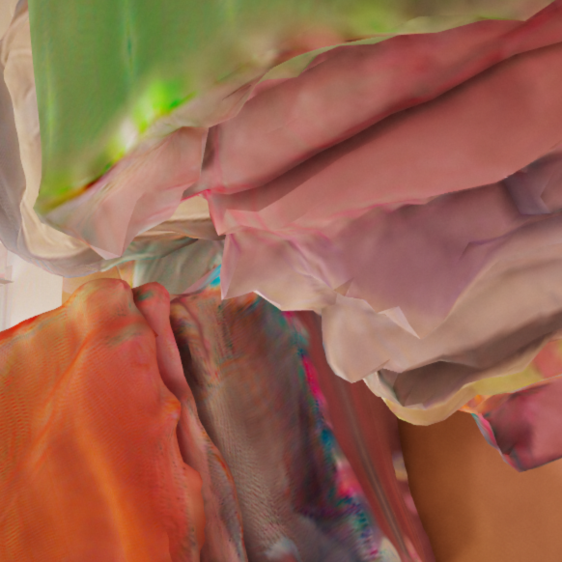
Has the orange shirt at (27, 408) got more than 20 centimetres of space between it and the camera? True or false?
true
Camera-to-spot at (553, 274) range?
roughly 15.0 centimetres
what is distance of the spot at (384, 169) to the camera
roughly 13.0 centimetres
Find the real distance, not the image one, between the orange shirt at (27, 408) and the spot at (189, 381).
roughly 7.7 centimetres
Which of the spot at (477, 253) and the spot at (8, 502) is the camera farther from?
the spot at (8, 502)
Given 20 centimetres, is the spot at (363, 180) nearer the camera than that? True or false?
true
